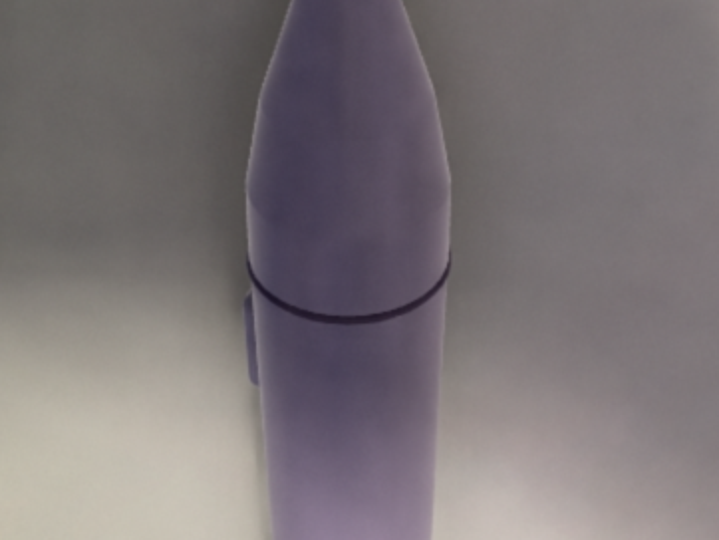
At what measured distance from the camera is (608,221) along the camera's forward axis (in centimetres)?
13.6

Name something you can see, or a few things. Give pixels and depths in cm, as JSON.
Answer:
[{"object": "light purple tapered cylinder", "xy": [340, 225], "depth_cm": 10.6}]

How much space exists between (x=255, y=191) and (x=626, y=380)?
0.067 meters

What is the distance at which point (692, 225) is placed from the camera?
5.40 inches

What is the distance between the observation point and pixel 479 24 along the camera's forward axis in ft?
0.387

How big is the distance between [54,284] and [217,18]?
4.1 cm

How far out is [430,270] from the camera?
114mm

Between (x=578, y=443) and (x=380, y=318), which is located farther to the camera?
(x=578, y=443)

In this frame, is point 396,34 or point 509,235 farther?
point 509,235

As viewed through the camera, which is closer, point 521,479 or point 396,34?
point 396,34

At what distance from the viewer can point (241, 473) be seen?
16.0 cm

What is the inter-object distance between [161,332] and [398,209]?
0.156 feet

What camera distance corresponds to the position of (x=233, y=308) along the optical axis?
14.0 cm

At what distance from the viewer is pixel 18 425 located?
0.151 meters

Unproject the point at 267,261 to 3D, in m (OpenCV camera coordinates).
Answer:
(-0.009, -0.001, 0.113)

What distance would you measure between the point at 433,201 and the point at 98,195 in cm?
4.2

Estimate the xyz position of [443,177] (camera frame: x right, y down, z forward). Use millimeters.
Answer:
(8, -9, 111)

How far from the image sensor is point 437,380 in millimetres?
128
